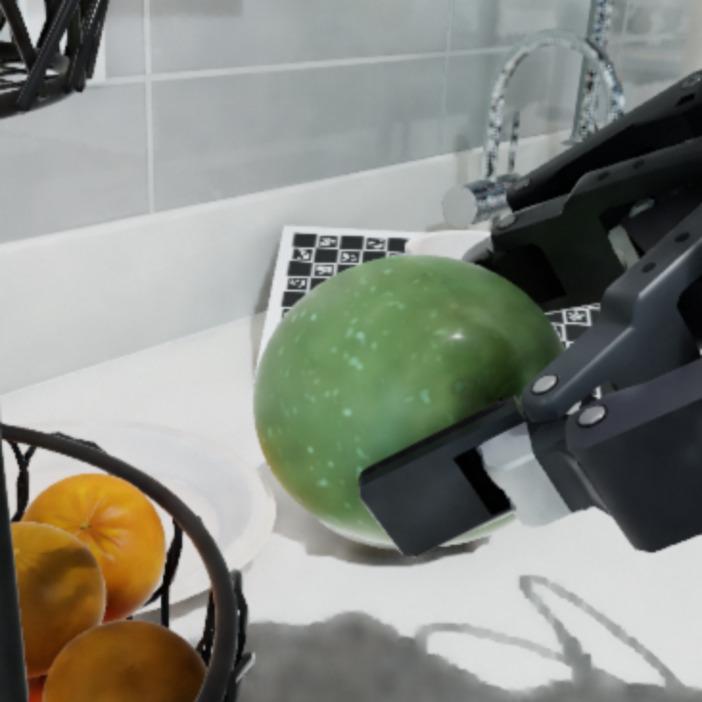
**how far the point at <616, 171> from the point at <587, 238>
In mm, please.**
17 mm

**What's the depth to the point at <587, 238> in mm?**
262 mm

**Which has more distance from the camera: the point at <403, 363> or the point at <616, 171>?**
the point at <616, 171>

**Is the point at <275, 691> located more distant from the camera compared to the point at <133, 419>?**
no

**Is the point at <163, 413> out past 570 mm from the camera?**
yes

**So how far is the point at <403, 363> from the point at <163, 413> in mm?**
525 mm

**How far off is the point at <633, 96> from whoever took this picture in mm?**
1476 mm

